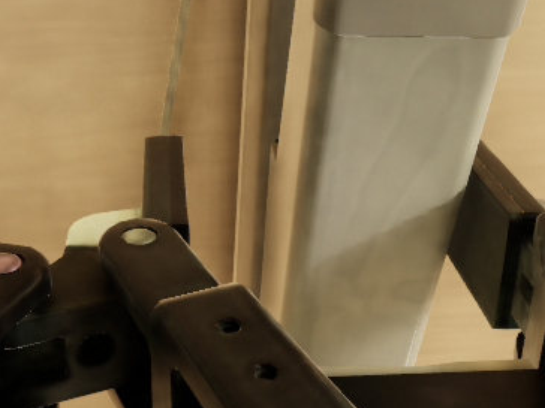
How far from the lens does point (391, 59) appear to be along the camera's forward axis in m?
0.130

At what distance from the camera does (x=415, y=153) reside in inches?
5.62

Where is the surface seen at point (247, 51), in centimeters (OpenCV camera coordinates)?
(-0.5, -3.2, 17.9)

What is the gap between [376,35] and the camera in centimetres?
12.7

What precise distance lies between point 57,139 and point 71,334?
8.2 cm

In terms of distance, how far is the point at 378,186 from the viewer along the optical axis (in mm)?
146

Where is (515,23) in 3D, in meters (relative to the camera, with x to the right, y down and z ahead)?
(0.036, -0.027, 0.129)

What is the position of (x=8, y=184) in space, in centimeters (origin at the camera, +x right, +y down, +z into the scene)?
(-6.0, -0.4, 19.4)

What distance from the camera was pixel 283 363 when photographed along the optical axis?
0.303 feet

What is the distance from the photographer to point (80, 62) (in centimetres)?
18.2

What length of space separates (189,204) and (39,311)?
0.089 metres

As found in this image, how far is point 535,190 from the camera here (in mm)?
213

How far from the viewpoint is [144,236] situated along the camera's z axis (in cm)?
12.2

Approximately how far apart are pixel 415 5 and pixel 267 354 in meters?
0.058

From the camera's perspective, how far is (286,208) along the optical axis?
159 millimetres

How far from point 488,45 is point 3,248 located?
0.077m

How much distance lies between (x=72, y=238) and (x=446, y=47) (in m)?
0.064
